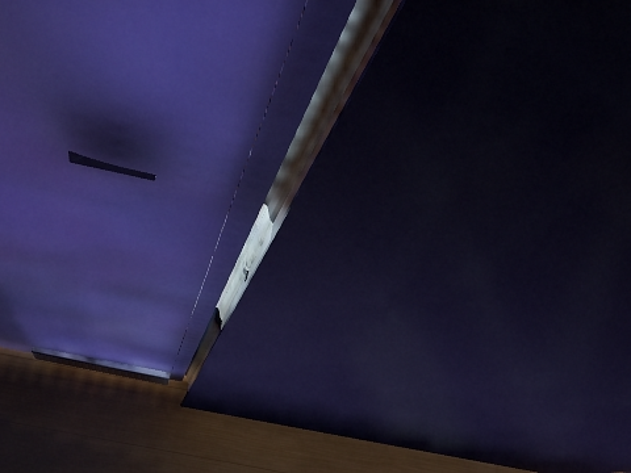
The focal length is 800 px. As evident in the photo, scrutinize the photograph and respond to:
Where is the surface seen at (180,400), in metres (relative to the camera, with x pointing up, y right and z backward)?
(-0.371, -0.305, -1.798)

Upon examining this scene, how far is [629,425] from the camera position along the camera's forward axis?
123.6 cm

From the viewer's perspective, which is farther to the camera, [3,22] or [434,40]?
[3,22]

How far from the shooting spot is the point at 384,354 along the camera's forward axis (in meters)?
1.040

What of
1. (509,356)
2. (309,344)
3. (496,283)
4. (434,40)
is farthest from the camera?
(309,344)

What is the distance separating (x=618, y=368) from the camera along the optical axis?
937 mm

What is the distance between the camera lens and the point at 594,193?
0.534 metres

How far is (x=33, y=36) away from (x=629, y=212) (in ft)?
1.405

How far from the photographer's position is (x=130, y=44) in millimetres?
540

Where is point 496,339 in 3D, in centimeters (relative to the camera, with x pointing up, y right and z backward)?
(-11.6, 20.2, -89.9)

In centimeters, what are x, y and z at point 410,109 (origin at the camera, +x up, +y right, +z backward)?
(7.4, 5.6, -46.8)

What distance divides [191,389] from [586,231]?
1.094 meters

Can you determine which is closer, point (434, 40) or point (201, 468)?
point (434, 40)

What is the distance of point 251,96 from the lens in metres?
0.582

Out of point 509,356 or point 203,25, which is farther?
point 509,356

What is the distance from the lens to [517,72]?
41.9cm

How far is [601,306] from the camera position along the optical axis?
0.744 meters

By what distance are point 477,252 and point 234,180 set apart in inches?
8.94

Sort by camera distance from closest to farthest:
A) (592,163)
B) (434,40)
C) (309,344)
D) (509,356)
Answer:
(434,40), (592,163), (509,356), (309,344)

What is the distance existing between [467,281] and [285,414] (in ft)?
3.319

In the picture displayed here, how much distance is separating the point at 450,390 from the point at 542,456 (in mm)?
600

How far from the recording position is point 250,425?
5.957 feet

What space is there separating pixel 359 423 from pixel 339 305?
832 mm
